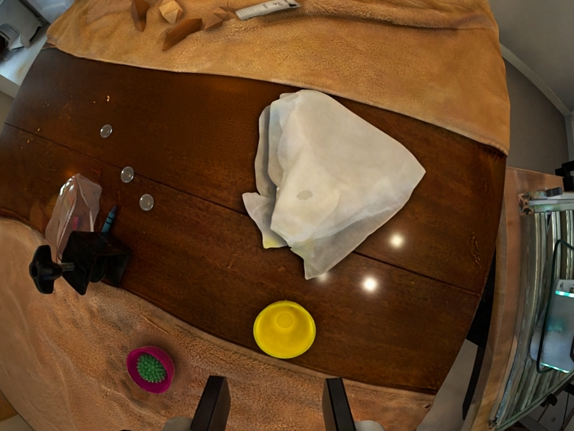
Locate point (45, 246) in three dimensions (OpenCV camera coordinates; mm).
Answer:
(-217, 28, 147)

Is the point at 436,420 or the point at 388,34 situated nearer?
the point at 388,34

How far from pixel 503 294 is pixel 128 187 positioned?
601 mm

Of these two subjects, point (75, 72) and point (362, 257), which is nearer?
point (362, 257)

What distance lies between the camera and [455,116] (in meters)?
0.258

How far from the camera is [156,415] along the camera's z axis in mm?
228

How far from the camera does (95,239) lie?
216mm

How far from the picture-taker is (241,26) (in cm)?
25.8

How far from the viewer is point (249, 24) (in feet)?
0.848

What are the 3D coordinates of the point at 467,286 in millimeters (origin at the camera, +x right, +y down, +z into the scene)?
(235, 92, 254)

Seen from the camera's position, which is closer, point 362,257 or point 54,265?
point 54,265

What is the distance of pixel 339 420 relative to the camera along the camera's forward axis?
0.069 m

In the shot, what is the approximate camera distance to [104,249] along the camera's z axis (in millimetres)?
211

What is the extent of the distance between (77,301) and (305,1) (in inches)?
20.70

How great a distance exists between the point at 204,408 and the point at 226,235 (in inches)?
7.75

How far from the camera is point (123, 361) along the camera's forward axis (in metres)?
0.244

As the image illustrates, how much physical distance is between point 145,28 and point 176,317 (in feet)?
1.418

